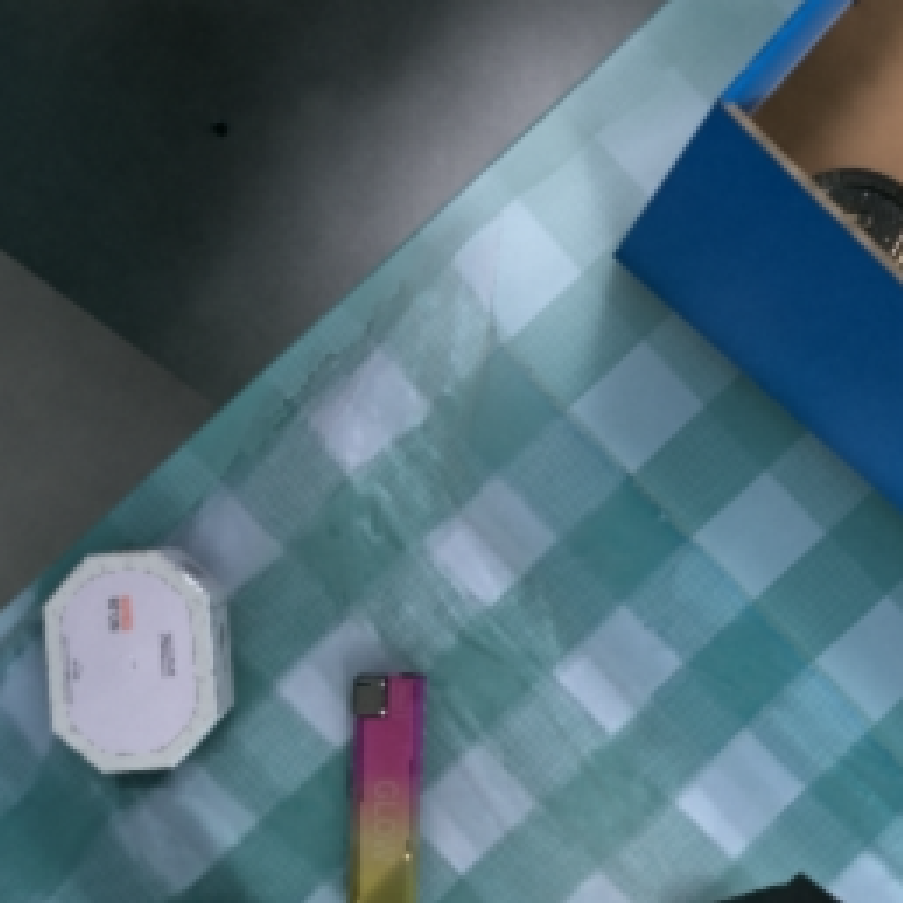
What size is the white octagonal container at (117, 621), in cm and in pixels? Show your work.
Real size ≈ 6.8 cm
Edges: (130, 549), (147, 769)
Size in pixels = √((147 − 130)² + (769 − 549)²) = 221 px
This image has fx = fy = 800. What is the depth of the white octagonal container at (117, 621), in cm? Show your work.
Depth = focal length × real size ÷ size in pixels = 800 × 6.8 ÷ 221 = 24.6 cm
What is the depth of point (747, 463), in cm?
28.0
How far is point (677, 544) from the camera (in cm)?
27.8
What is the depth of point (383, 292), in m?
0.274
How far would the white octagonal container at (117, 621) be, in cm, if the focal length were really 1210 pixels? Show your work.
Depth = focal length × real size ÷ size in pixels = 1210 × 6.8 ÷ 221 = 37.2 cm
